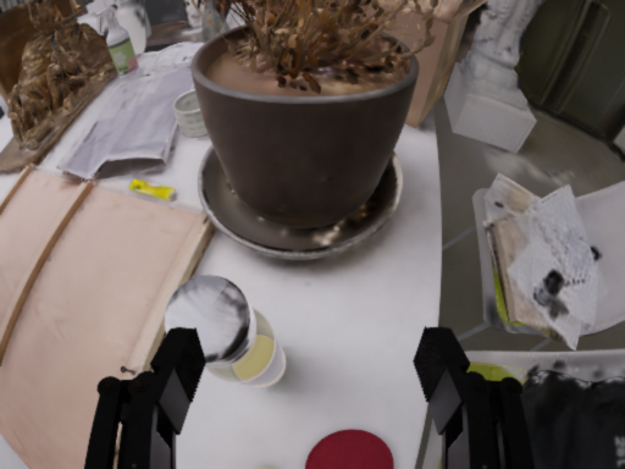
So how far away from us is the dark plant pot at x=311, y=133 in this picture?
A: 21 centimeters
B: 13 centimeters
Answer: A: 21 centimeters
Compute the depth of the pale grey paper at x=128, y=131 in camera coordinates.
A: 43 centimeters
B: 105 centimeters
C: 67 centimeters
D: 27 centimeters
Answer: A: 43 centimeters
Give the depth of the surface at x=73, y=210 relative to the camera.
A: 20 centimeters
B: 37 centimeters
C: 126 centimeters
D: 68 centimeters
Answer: B: 37 centimeters
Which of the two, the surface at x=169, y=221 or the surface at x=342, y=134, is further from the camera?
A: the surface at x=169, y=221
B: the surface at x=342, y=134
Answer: A: the surface at x=169, y=221
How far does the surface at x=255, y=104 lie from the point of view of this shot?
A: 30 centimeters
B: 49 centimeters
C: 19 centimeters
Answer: C: 19 centimeters
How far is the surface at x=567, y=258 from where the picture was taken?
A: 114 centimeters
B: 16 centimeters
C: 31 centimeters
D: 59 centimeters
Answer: D: 59 centimeters
